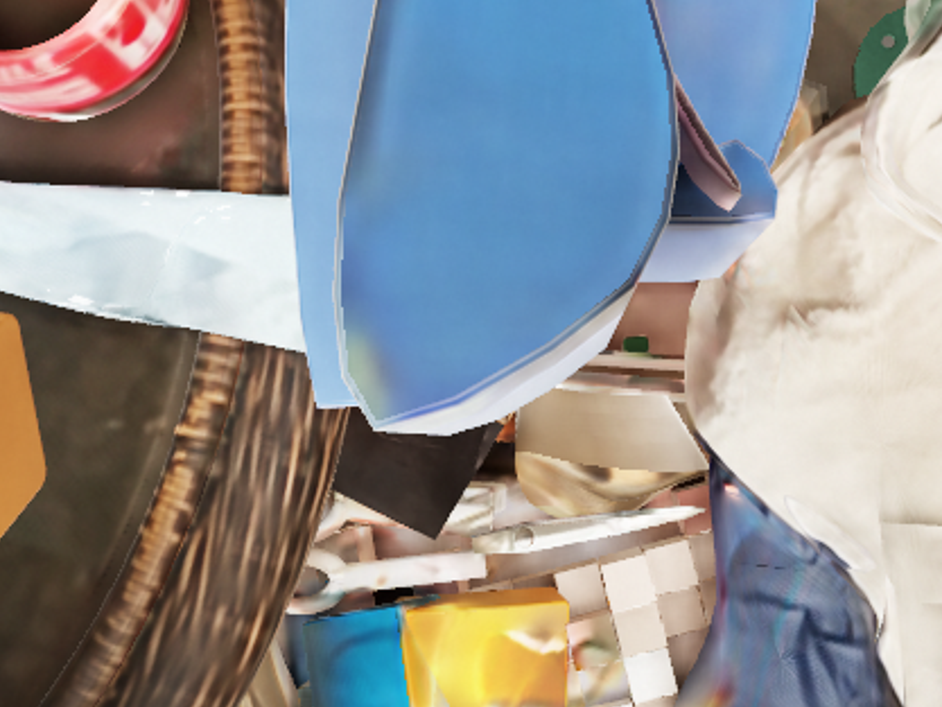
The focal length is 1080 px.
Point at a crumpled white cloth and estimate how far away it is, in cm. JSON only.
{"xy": [904, 202], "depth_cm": 50.4}
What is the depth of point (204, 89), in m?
0.438
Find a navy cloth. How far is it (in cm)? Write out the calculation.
Position in the image: (841, 687)
Edge pixels: (709, 630), (903, 659)
Size in pixels = sqrt((903 - 709)^2 + (659 - 630)^2) = 196 px
Real size ≈ 9.0 cm
Distance from the camera = focal length * real size / size in pixels = 1080 * 9.0 / 196 = 49.6 cm
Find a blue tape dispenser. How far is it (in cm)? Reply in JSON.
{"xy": [480, 249], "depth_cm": 9.1}
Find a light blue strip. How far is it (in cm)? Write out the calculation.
Position in the image: (109, 233)
Edge pixels: (79, 311), (89, 187)
Size in pixels = sqrt((89 - 79)^2 + (311 - 187)^2) = 124 px
Real size ≈ 4.7 cm
Distance from the camera = focal length * real size / size in pixels = 1080 * 4.7 / 124 = 40.9 cm
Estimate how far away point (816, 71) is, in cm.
118.8
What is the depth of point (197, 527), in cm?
39.8
